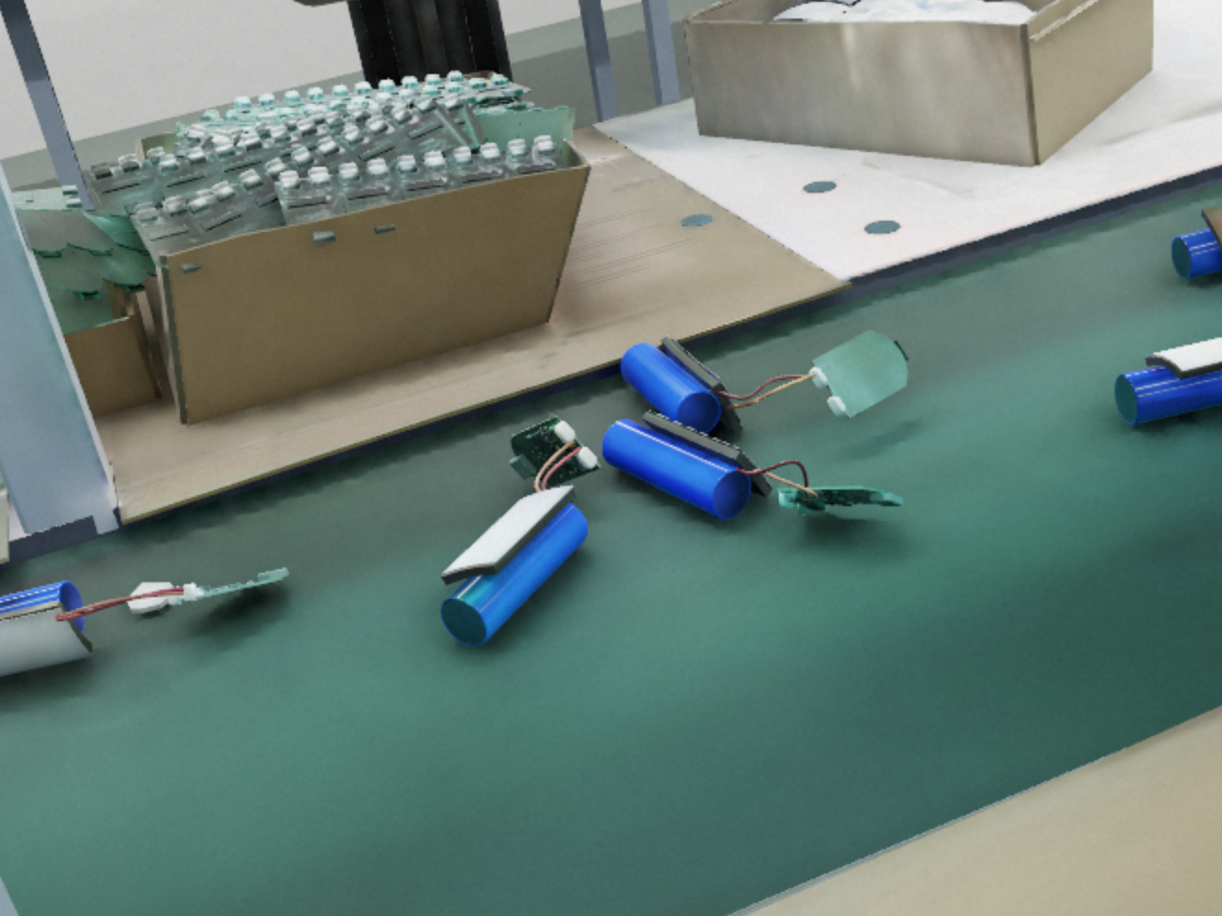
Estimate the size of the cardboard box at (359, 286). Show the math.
Physical size ≈ 19.3 cm
Endpoints: (159, 342), (574, 227)
Apparent size = sqrt((574 - 159)^2 + (342 - 227)^2) = 431 px
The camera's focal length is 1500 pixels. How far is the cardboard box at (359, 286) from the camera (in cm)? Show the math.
Distance from the camera = focal length * physical size / apparent size = 1500 * 19.3 / 431 = 67.2 cm
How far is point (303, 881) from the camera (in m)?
0.429
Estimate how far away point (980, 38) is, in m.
0.780
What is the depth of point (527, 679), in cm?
49.6
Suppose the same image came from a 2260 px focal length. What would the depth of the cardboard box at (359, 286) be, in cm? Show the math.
Distance from the camera = focal length * physical size / apparent size = 2260 * 19.3 / 431 = 101.2 cm
